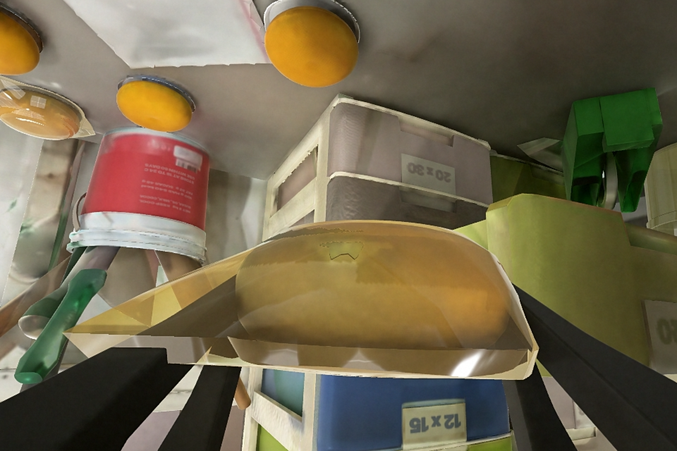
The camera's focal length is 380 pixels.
[request] With 800mm more along my pointing direction, would I still be short of the green tape dispenser?
[reply] No.
[request] How much farther forward along the gripper's pointing direction is the round yellow pastry seen at [309, 34] than the fingertips? Tell me briefly.
[reply] 270mm along the approach axis.
[request] Is the target, the green handled knife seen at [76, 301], left or right of where the fingers are? Tell me briefly.
[reply] Left, judging by the image.
